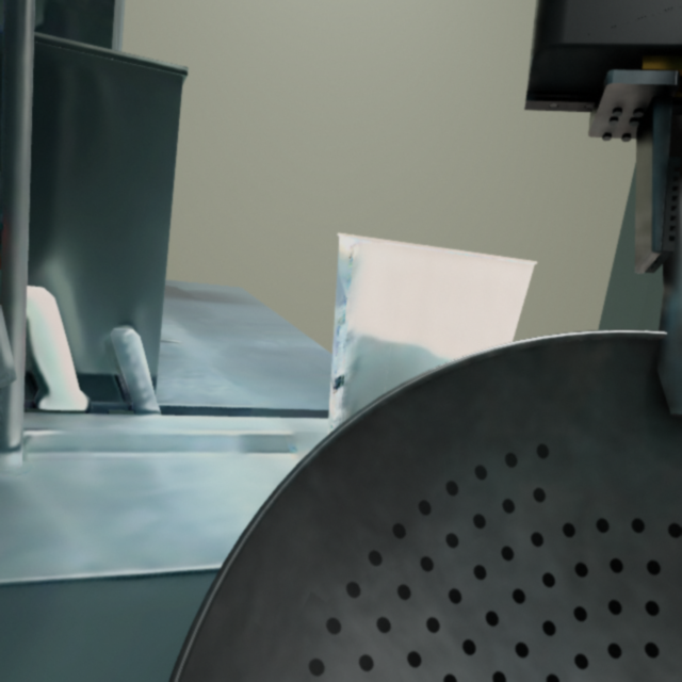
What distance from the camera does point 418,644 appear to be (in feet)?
0.638

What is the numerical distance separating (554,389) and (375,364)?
28.2 cm

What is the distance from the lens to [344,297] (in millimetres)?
521

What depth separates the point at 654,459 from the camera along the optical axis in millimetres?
217

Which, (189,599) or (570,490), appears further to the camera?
(189,599)

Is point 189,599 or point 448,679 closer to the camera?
point 448,679

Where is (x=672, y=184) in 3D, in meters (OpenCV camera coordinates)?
(0.125, -0.059, 0.219)

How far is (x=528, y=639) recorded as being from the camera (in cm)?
20.2

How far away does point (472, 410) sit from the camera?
21.8cm

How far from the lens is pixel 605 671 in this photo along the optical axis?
0.199 m

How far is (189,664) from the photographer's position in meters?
0.160

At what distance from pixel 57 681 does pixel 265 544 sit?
1.009ft

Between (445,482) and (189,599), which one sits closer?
(445,482)

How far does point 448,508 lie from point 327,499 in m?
0.046

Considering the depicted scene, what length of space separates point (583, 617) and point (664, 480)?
5.8 centimetres

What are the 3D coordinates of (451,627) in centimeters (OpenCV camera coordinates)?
(3.8, 9.8, 20.0)

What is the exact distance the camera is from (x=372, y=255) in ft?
1.592
